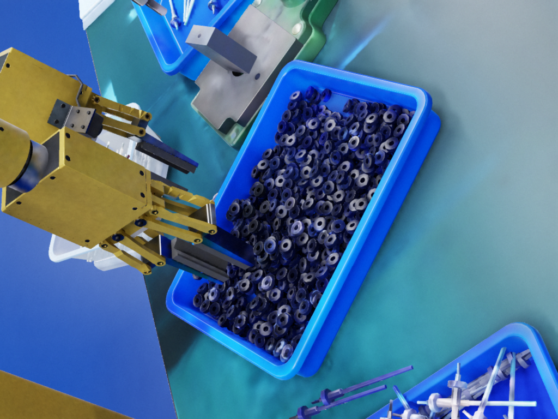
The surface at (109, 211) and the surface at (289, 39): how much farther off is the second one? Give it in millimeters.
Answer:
294
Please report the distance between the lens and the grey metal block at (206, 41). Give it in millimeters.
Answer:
1211
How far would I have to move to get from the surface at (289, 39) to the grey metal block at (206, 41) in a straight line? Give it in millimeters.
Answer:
92
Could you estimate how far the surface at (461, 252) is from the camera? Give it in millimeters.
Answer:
974
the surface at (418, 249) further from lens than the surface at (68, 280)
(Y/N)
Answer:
N
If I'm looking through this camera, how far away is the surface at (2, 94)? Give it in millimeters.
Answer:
1103
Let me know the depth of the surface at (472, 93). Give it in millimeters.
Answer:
1042
